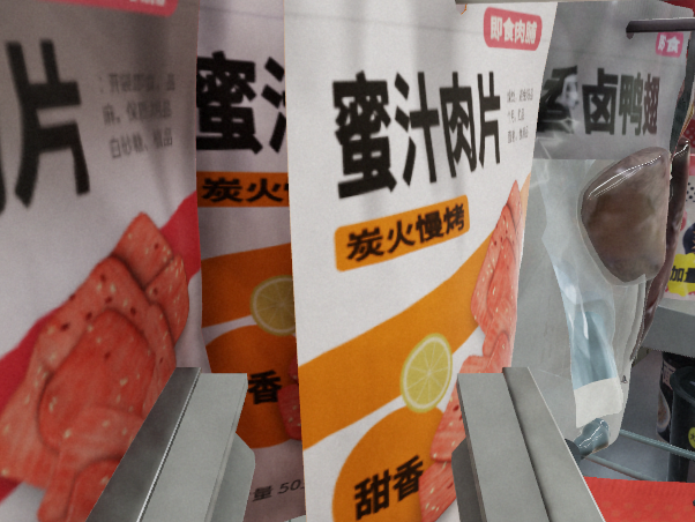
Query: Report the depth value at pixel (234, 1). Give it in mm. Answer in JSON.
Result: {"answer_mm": 189}
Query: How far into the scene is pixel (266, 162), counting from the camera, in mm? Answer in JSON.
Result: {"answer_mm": 203}
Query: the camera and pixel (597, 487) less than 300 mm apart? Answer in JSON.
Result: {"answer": false}
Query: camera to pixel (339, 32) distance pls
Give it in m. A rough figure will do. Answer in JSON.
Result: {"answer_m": 0.14}
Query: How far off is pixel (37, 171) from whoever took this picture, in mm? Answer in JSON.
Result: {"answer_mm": 119}
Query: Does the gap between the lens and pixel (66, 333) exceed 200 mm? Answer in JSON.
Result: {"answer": false}
